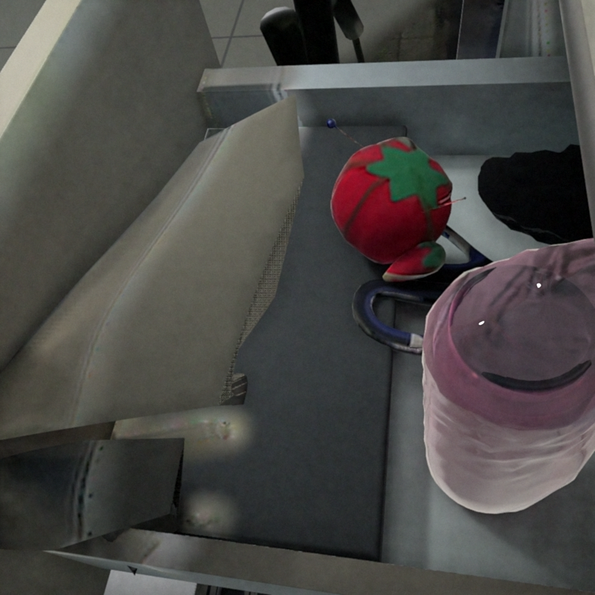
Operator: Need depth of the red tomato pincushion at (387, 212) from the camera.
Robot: Roughly 8.4 in.
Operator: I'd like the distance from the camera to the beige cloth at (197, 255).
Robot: Roughly 7.1 in.
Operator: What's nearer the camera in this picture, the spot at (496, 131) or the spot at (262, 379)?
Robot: The spot at (262, 379).
